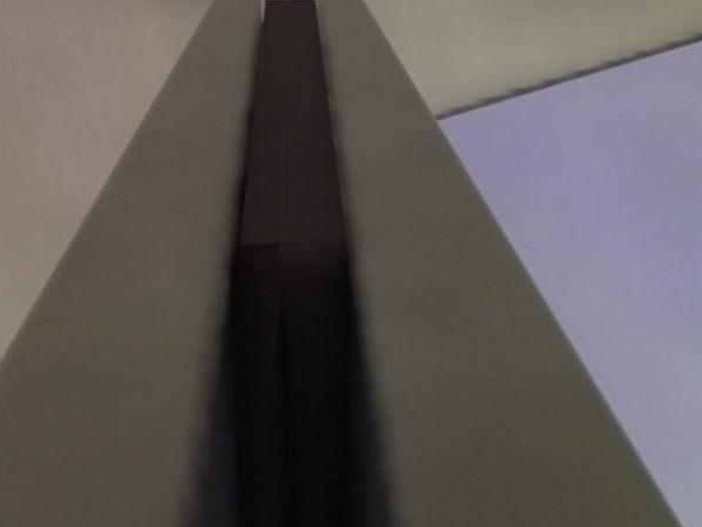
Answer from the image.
Q1. would 4.5 cm of forward travel leave the gripper short of the surface at (665, 470)
Reply YES or NO.
A1. YES.

Q2. how far sideways is the surface at (665, 470) from the tool tip
A2. 8.3 cm right.

Q3. Find the left/right offset of the surface at (88, 79) relative to the tips of the gripper.
A3. 3.6 cm left.

